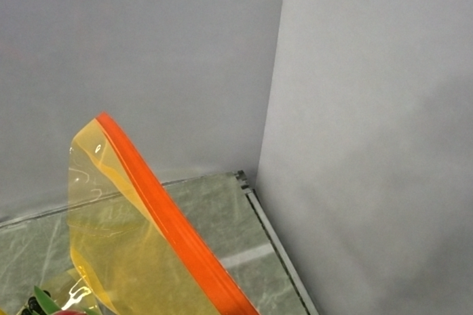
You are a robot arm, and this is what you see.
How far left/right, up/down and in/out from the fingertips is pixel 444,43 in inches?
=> 5.5 to the right, 5.0 up and 2.5 forward
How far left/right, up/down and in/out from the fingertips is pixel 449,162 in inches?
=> 5.9 to the right, 1.9 up and 2.2 forward
